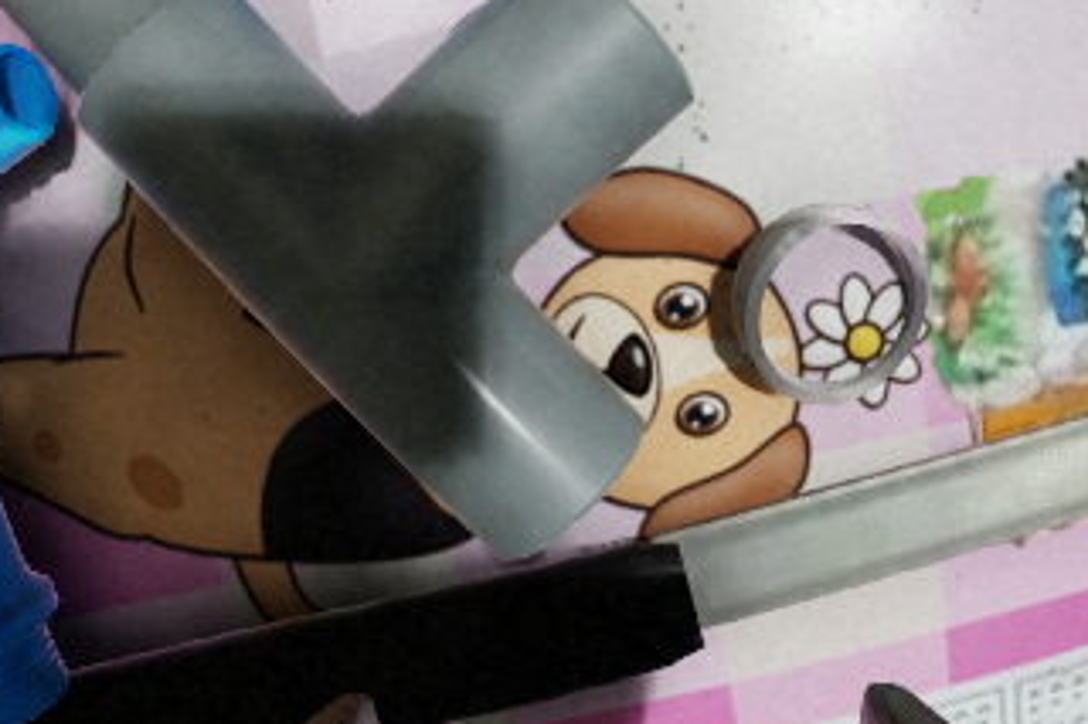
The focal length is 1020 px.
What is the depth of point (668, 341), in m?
0.144
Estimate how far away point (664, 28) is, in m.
0.130
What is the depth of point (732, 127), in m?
0.135
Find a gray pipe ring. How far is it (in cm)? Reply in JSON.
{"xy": [783, 239], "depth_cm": 12.8}
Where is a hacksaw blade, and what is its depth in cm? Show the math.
Position in the image: (219, 712)
Edges: (669, 527), (701, 649)
Size in the image = √((701 − 669)² + (649 − 527)²) = 126 px
Actual size ≈ 1.9 cm
Distance from the camera = focal length × actual size / size in the image = 1020 × 1.9 / 126 = 15.4 cm
